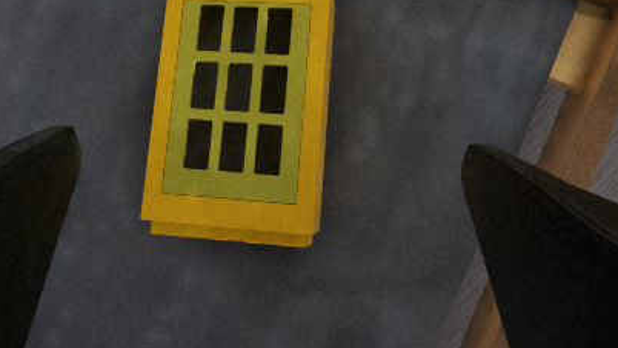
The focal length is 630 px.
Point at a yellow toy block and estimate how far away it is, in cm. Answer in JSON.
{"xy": [269, 224], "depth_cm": 22.1}
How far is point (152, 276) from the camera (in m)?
0.26
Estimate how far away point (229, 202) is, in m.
0.23
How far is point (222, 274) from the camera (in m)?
0.26
